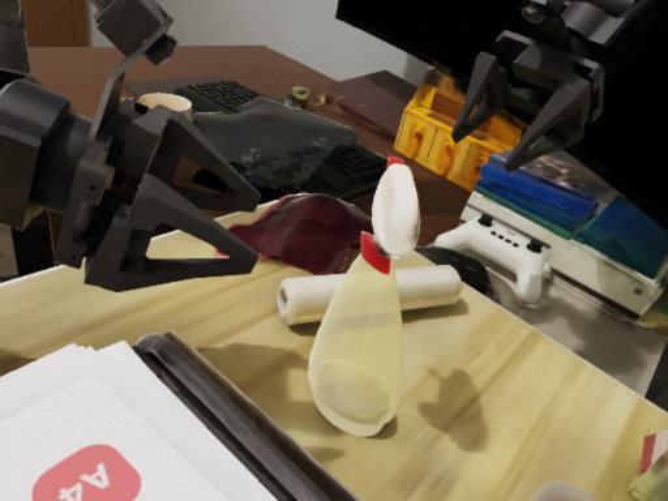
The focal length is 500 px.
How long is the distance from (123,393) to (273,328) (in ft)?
0.882

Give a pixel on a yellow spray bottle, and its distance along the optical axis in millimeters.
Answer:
[351,347], 358 millimeters

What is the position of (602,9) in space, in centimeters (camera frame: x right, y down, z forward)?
(23.6, -21.2, 43.7)

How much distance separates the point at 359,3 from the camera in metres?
1.185

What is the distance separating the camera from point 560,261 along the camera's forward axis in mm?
727

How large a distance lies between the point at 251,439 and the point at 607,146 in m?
0.610

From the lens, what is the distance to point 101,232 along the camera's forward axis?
280mm

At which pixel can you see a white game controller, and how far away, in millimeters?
(500, 238), 703 millimeters

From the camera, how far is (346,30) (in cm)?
172.5

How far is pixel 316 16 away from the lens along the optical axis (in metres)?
1.793

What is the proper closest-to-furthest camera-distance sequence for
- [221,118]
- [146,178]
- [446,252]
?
[146,178]
[446,252]
[221,118]

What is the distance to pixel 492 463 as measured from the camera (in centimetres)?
40.0

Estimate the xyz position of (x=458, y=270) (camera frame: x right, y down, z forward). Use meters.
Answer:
(0.159, 0.026, 0.633)

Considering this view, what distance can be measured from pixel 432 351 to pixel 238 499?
1.137 ft

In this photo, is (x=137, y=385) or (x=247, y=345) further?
(x=247, y=345)

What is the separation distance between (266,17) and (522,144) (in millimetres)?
1792

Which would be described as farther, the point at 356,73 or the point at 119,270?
the point at 356,73

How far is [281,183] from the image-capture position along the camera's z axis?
0.776m

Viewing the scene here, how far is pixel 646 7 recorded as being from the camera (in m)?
0.419
